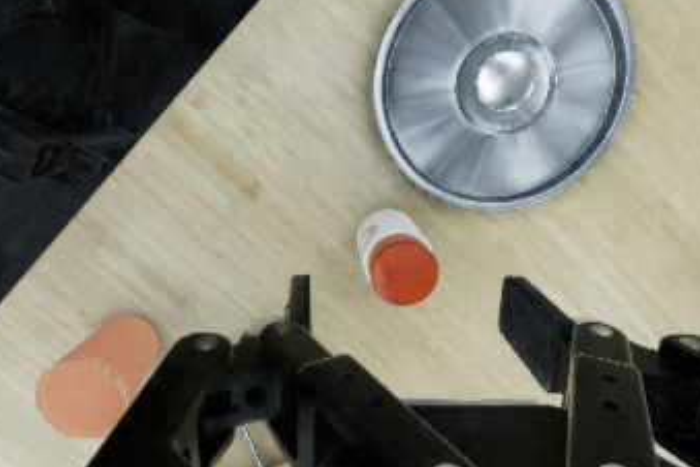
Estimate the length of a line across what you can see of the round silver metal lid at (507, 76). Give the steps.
Actual span ≈ 12.0 cm
Endpoints: (372, 76), (635, 76)
Span in pixels = 635 - 372 = 263 px
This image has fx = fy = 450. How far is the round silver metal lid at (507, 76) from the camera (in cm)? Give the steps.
Distance = focal length × actual span / span in pixels = 450 × 12.0 / 263 = 20.5 cm
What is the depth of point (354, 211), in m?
0.231
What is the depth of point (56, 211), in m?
1.002
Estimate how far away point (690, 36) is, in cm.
20.9
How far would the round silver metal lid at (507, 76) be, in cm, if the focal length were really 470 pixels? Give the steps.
Distance = focal length × actual span / span in pixels = 470 × 12.0 / 263 = 21.4 cm
